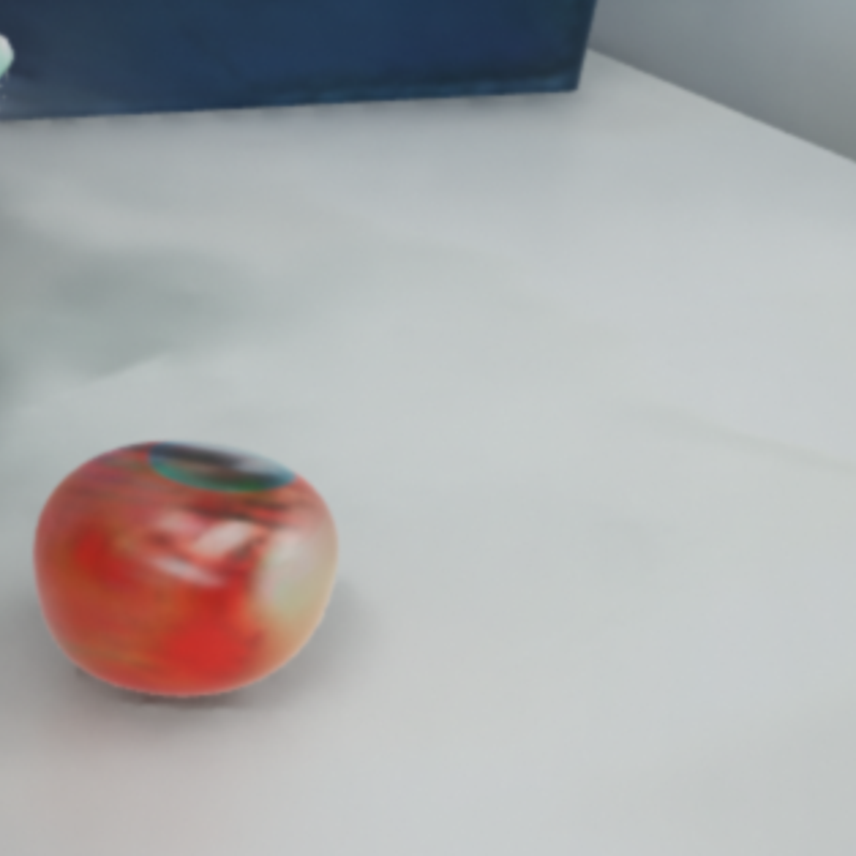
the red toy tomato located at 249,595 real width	5.9 centimeters.
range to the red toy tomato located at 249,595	31.6 centimeters.
